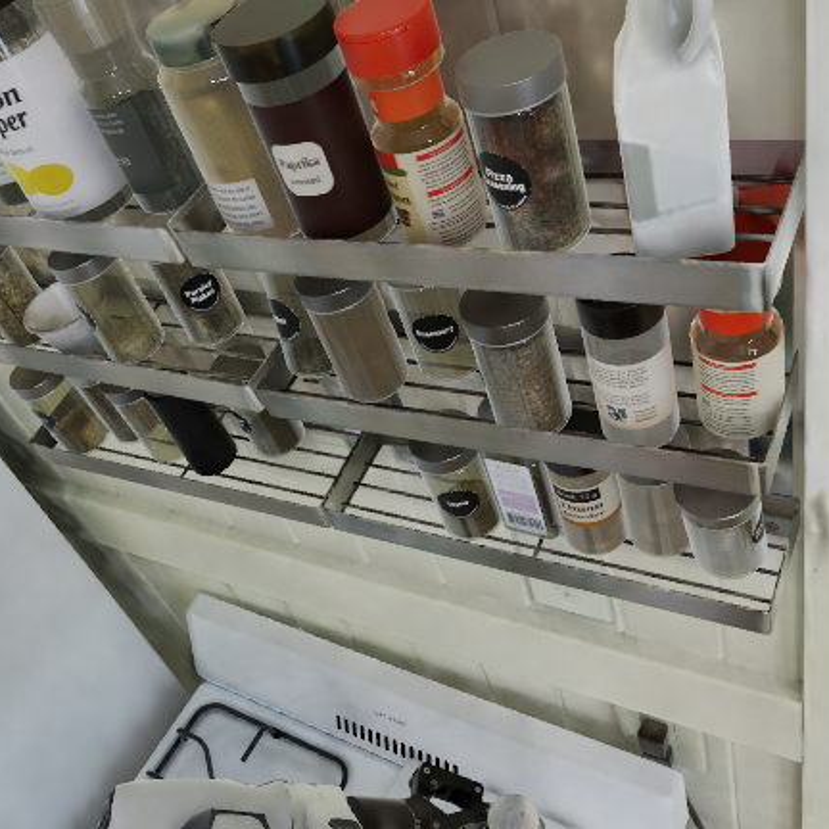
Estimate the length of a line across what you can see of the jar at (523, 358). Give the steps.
True span ≈ 4.1 cm
Edges: (479, 368), (558, 351)
Apparent span = √((558 − 479)² + (368 − 351)²) = 81 px
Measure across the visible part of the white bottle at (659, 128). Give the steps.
True span ≈ 4.0 cm
Edges: (618, 131), (726, 125)
Apparent span = √((726 − 618)² + (131 − 125)²) = 108 px
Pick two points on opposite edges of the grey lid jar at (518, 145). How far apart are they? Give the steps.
True span ≈ 4.2 cm
Edges: (477, 154), (575, 133)
Apparent span = √((575 − 477)² + (154 − 133)²) = 100 px
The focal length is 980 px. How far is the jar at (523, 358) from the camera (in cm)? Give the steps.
Distance from the camera = focal length × true span ÷ apparent span = 980 × 4.1 ÷ 81 = 49.6 cm
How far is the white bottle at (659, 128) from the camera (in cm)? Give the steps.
Distance from the camera = focal length × true span ÷ apparent span = 980 × 4.0 ÷ 108 = 36.3 cm
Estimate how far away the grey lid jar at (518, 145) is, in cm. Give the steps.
Distance from the camera = focal length × true span ÷ apparent span = 980 × 4.2 ÷ 100 = 41.2 cm
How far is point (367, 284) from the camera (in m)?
0.548
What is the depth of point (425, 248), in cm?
45.3
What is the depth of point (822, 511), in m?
0.558
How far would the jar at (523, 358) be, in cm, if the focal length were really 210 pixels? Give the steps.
Distance from the camera = focal length × true span ÷ apparent span = 210 × 4.1 ÷ 81 = 10.6 cm
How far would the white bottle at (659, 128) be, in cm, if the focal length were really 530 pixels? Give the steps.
Distance from the camera = focal length × true span ÷ apparent span = 530 × 4.0 ÷ 108 = 19.6 cm
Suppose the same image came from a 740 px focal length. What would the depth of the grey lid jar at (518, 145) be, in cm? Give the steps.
Distance from the camera = focal length × true span ÷ apparent span = 740 × 4.2 ÷ 100 = 31.1 cm
